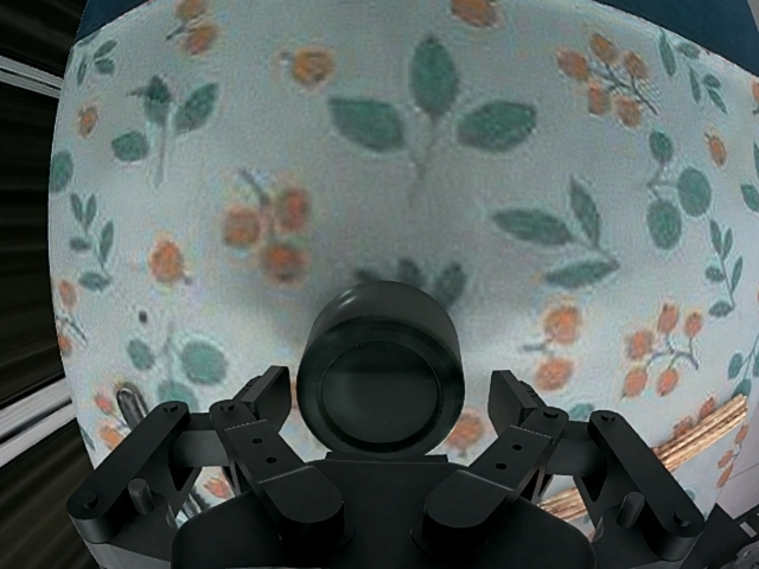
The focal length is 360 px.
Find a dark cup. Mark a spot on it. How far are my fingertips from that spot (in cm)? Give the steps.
Where the fingertips would meet: pixel (390, 385), depth ≈ 15.0 cm
Dark cup: pixel (369, 394), depth ≈ 13.2 cm
Ahead = object depth - fingertip depth = 13.2 - 15.0 = -1.8 cm
Right of the fingertips ≈ -0.8 cm
Down from the fingertips ≈ -0.2 cm
Straight-line distance = √(ahead² + right² + down²) = √((-1.8)² + (-0.8)² + (-0.2)²) = 2.0 cm
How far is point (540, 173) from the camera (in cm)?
16.0
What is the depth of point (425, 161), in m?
0.162
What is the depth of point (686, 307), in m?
0.166
